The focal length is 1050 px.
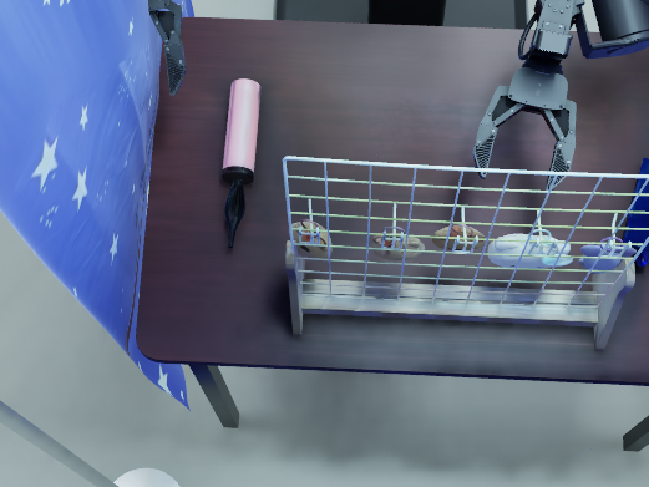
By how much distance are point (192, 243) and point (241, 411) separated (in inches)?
29.41

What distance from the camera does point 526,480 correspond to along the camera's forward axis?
2.211 metres

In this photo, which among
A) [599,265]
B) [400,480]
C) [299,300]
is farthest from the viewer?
[400,480]

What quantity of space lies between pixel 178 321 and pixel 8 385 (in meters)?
0.895

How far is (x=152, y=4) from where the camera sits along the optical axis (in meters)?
1.426

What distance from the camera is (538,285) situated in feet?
5.219

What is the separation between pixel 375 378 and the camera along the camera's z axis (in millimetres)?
2301

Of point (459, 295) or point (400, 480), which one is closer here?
point (459, 295)

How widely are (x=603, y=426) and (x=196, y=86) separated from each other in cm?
116.4

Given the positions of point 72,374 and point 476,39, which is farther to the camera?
point 72,374

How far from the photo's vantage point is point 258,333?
1.574 metres

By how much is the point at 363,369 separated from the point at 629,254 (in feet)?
1.373

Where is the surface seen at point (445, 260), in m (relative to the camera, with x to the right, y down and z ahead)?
(0.186, 0.027, 1.609)

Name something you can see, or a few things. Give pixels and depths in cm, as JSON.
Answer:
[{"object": "white wire grid display rack", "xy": [466, 309], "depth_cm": 154.6}]

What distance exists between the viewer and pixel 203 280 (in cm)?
160.7

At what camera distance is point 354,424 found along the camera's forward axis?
2.264 meters

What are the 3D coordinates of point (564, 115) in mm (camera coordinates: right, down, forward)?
(323, -172, 1408)

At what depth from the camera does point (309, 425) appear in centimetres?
226.5
